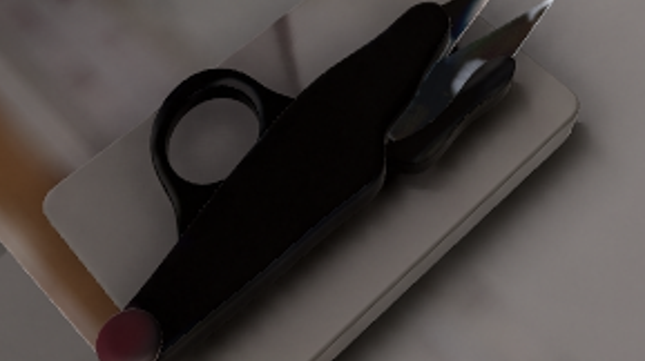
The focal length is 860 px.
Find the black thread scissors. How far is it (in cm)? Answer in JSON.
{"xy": [262, 203], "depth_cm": 18.1}
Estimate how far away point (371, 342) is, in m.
0.192
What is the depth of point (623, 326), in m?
0.192
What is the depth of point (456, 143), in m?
0.200
